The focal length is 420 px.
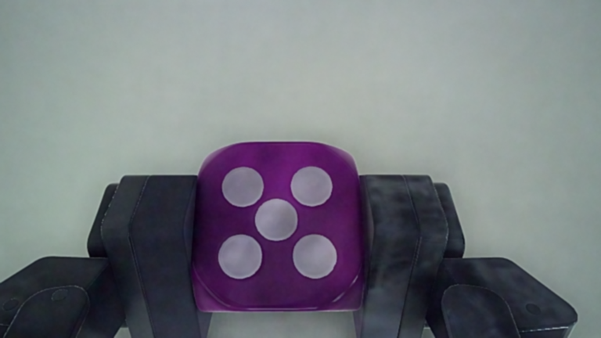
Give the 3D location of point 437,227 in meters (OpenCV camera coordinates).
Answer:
(0.025, 0.011, 0.077)

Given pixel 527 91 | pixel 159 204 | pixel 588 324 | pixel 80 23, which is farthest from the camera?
pixel 80 23

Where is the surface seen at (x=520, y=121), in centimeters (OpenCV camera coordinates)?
(7.4, -1.6, 14.0)

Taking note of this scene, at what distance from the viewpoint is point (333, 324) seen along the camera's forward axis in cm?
12.1

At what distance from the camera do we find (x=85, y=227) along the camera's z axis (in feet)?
0.443

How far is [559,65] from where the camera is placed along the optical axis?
0.147m

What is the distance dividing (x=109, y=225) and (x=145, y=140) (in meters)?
0.073

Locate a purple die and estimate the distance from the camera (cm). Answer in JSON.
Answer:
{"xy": [275, 195], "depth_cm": 8.7}

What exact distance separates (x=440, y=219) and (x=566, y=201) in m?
0.078

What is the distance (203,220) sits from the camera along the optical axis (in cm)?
8.5

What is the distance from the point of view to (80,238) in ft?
0.439

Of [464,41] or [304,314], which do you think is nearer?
[304,314]

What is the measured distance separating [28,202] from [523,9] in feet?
0.622

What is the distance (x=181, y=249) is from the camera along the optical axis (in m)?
0.079

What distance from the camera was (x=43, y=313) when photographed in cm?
6.6

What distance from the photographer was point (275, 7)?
16.3 cm

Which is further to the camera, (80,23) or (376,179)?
(80,23)
